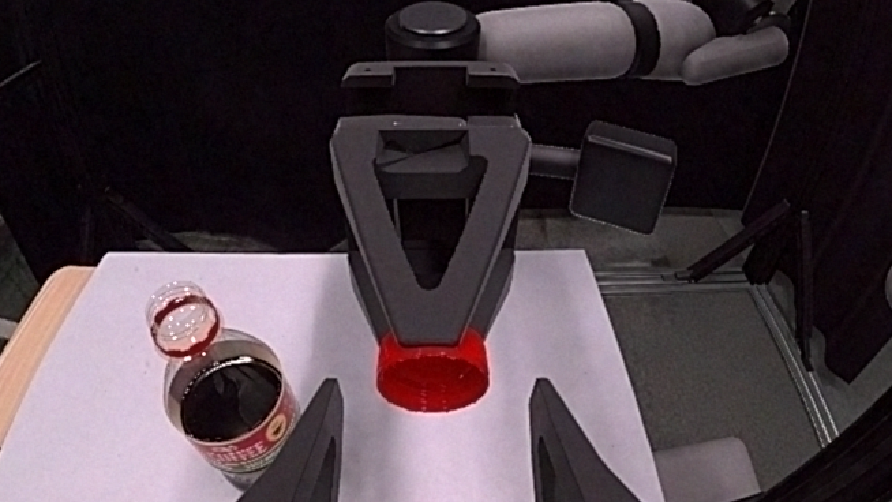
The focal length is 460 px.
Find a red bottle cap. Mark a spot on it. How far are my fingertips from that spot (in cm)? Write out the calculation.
Where the fingertips would meet: at (436, 390), depth: about 11.7 cm
Red bottle cap: at (434, 375), depth: about 12.8 cm
Forward = object depth - fingertip depth = 12.8 - 11.7 = 1.1 cm
Right of the fingertips: about -0.1 cm
Down from the fingertips: about 0.0 cm
Straight-line distance = sqrt(forward^2 + right^2 + down^2) = sqrt(1.1^2 + (-0.1)^2 + 0.0^2) = 1.1 cm
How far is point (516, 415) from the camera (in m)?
0.287
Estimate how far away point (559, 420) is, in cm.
9.5
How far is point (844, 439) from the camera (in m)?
0.295
